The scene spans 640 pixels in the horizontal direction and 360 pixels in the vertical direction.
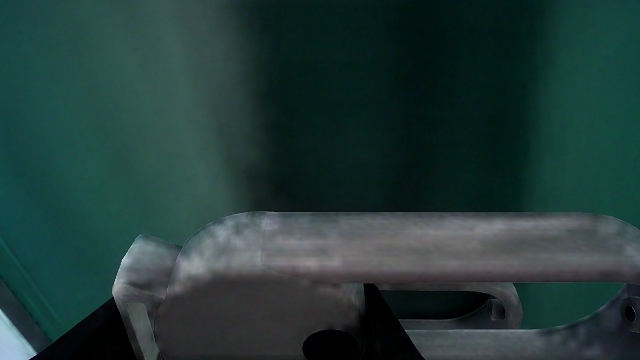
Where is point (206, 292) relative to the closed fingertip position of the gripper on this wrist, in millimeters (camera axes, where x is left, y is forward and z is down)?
(8, -22, -7)

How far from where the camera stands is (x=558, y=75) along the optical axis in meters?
0.16

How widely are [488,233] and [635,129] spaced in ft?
0.36

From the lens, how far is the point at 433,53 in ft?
0.52

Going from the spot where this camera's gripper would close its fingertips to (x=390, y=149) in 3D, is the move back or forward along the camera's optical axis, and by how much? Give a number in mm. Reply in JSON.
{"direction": "forward", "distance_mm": 52}

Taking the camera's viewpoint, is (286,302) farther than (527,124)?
No

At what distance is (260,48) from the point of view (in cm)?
15.6

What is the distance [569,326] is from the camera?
0.464 ft

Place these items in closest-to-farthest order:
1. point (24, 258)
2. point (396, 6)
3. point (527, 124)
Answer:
point (396, 6) → point (527, 124) → point (24, 258)

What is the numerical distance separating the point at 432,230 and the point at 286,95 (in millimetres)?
80

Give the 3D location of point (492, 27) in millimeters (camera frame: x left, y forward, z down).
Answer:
(-57, 153, -51)

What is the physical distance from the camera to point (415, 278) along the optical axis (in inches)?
4.03

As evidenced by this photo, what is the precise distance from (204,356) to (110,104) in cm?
9.9

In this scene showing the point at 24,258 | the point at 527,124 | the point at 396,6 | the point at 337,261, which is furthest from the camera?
the point at 24,258

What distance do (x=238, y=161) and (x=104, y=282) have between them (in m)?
0.10

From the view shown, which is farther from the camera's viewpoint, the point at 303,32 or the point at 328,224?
the point at 303,32

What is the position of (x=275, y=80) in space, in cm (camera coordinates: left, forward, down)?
(1.6, 16.2, -3.5)

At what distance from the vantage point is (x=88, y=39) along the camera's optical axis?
0.502 ft

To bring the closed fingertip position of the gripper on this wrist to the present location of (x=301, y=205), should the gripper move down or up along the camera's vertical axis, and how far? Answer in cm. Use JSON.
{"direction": "up", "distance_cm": 2.2}

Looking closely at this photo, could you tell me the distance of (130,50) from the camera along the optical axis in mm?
155

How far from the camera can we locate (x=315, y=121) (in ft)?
0.56

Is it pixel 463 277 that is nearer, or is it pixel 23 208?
pixel 463 277

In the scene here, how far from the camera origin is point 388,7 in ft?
0.49

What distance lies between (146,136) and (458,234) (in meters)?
0.12

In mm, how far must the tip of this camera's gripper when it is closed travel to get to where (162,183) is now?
81

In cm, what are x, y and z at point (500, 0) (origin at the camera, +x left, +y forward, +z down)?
(-5.8, 14.8, -5.8)

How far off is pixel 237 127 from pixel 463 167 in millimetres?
90
